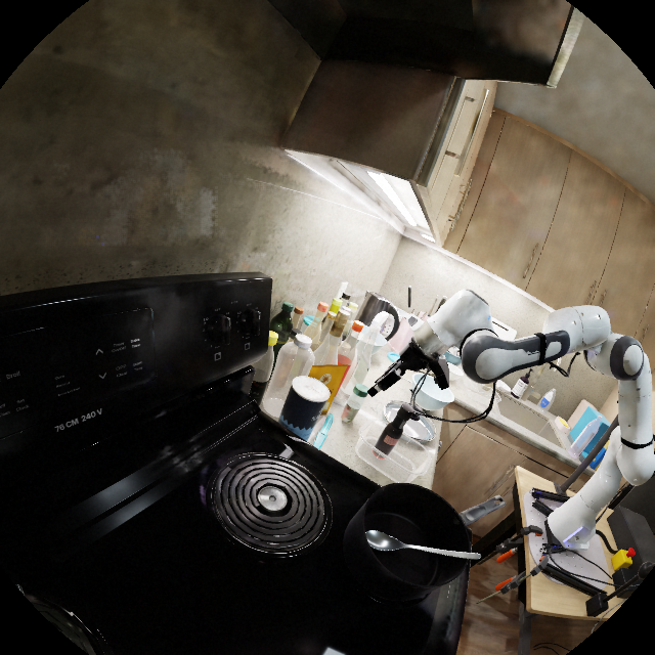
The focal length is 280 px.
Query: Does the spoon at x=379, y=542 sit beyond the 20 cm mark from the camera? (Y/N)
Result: Y
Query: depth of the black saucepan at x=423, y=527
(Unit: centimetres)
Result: 39.9 cm.
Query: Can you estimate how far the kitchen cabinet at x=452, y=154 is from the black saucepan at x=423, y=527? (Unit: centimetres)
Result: Looks like 66.6 cm.
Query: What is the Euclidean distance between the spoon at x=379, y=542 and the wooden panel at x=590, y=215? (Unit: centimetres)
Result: It comes to 173.4 cm.
